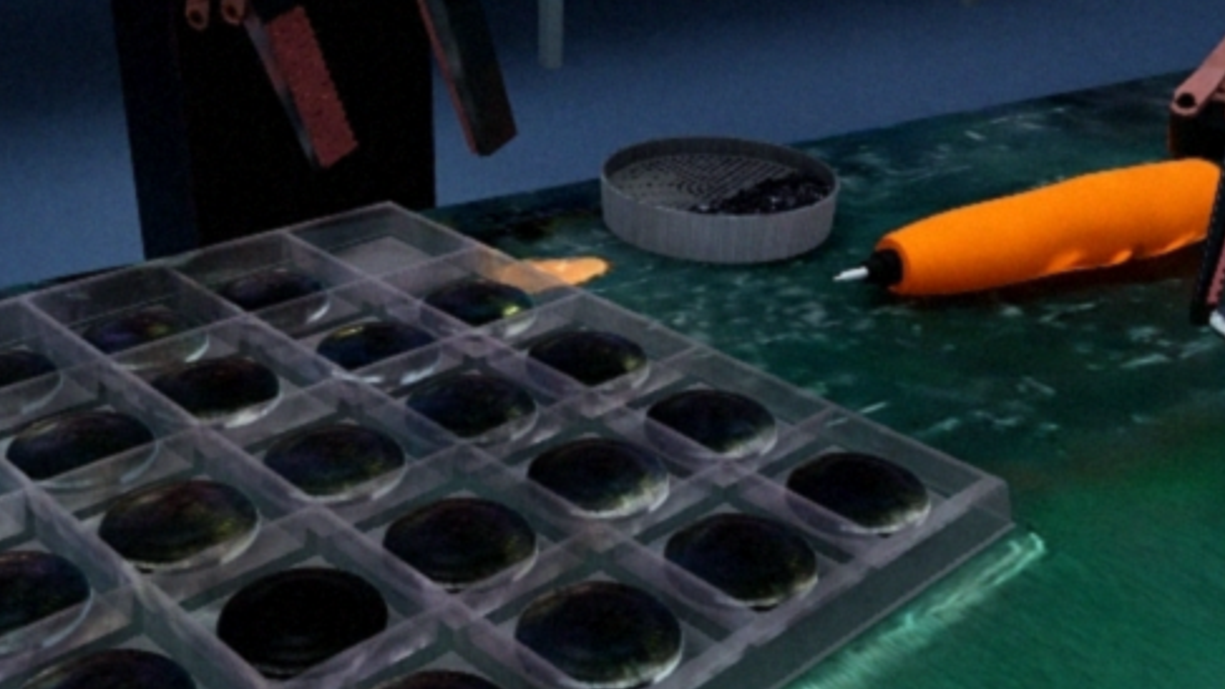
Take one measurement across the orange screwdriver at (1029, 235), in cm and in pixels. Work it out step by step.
Real size ≈ 3.6 cm
Edges: (1021, 193), (1037, 276)
Apparent size = sqrt((1037 - 1021)^2 + (276 - 193)^2) = 85 px
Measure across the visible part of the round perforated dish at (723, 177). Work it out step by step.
Real size ≈ 10.6 cm
Edges: (601, 199), (836, 199)
Apparent size = 836 - 601 = 235 px
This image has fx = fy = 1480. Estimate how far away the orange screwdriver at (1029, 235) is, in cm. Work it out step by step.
Depth = focal length * real size / apparent size = 1480 * 3.6 / 85 = 62.7 cm
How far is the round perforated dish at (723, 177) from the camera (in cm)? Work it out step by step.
Depth = focal length * real size / apparent size = 1480 * 10.6 / 235 = 66.8 cm
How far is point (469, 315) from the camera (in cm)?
56.3
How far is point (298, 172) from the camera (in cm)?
79.6
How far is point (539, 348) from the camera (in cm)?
54.3
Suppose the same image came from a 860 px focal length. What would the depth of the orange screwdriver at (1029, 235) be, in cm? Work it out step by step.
Depth = focal length * real size / apparent size = 860 * 3.6 / 85 = 36.4 cm
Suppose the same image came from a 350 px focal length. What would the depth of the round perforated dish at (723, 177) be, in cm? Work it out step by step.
Depth = focal length * real size / apparent size = 350 * 10.6 / 235 = 15.8 cm
